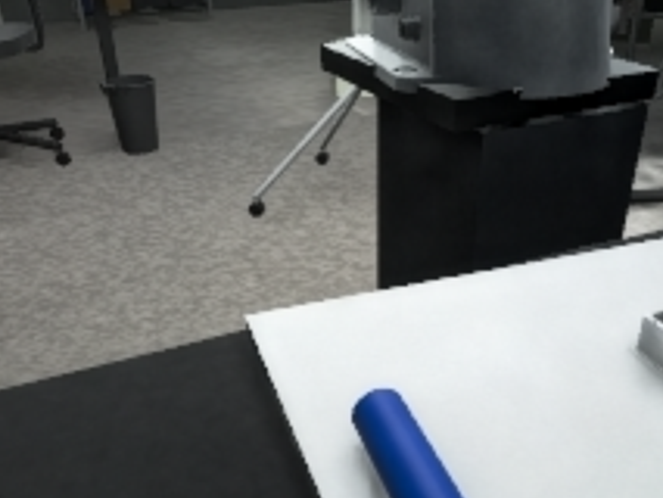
Q: Pick the nearer of pixel x=378, y=424 and pixel x=518, y=241.
A: pixel x=378, y=424
B: pixel x=518, y=241
A: A
Q: Pick the nearer of pixel x=645, y=446 and pixel x=228, y=415.
A: pixel x=645, y=446
B: pixel x=228, y=415
A: A
Q: Pick the nearer of pixel x=94, y=343 and pixel x=244, y=424.
A: pixel x=94, y=343
B: pixel x=244, y=424
A: B
Q: From where this photo was taken, how far away is pixel x=530, y=206?
A: 98.6 cm
B: 24.2 cm
C: 48.9 cm
A: C
